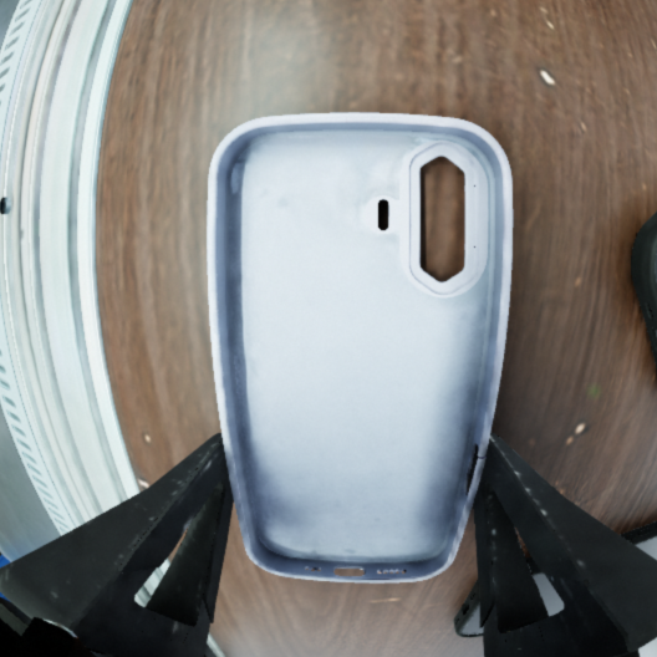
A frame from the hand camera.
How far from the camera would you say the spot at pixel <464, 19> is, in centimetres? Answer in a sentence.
The spot at pixel <464, 19> has a depth from the camera of 6.5 cm.
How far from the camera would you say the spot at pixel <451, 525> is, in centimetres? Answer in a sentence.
The spot at pixel <451, 525> has a depth from the camera of 10.1 cm.
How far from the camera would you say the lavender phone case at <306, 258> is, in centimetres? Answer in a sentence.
The lavender phone case at <306, 258> has a depth from the camera of 8.5 cm.
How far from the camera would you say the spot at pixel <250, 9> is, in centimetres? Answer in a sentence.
The spot at pixel <250, 9> has a depth from the camera of 7.2 cm.
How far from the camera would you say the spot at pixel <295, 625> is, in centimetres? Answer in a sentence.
The spot at pixel <295, 625> has a depth from the camera of 16.0 cm.
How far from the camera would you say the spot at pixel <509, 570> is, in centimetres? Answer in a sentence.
The spot at pixel <509, 570> has a depth from the camera of 6.8 cm.
